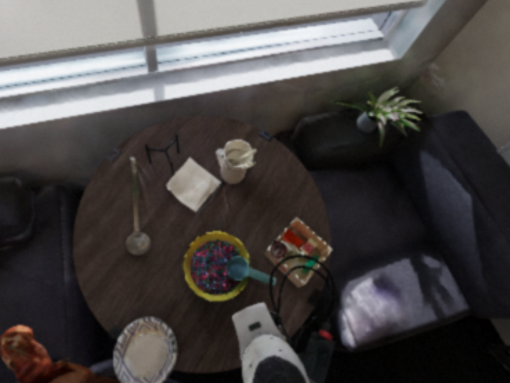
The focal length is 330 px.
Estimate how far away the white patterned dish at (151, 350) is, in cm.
78.0
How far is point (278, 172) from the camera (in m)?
1.086
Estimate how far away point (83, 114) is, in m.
1.370
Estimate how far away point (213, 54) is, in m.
1.546
